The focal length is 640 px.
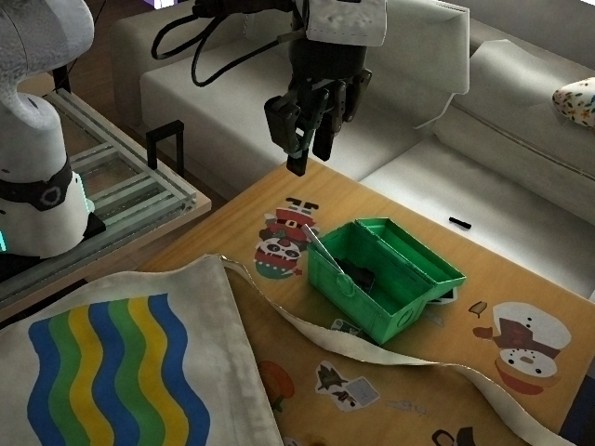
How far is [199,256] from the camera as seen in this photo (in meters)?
0.809

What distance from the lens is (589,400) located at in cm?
133.8

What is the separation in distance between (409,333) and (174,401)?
0.282 m

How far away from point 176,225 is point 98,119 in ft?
1.035

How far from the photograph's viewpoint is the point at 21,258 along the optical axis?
993 millimetres

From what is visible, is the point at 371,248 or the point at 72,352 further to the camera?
the point at 371,248

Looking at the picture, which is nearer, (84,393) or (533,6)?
(84,393)

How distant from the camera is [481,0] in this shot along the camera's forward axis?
7.667 ft

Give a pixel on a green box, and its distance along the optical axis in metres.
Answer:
[406,285], 0.759 metres

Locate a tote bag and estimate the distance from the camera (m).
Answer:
[190,337], 0.707 m

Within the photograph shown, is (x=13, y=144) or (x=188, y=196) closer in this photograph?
(x=13, y=144)

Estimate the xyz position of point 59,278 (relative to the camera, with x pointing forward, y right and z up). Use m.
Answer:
(1.036, -0.386, -0.090)

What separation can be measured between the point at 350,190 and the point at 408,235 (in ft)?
0.459

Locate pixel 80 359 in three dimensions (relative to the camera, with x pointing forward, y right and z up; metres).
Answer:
(0.675, -0.230, -0.144)

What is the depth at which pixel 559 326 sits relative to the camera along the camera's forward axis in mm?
782

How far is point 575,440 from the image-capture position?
1.263 meters

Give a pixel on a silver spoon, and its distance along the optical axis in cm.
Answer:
(327, 256), 75.6 cm

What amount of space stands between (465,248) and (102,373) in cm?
49.4

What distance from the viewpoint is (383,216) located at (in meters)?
0.905

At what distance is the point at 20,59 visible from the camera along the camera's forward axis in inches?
31.73
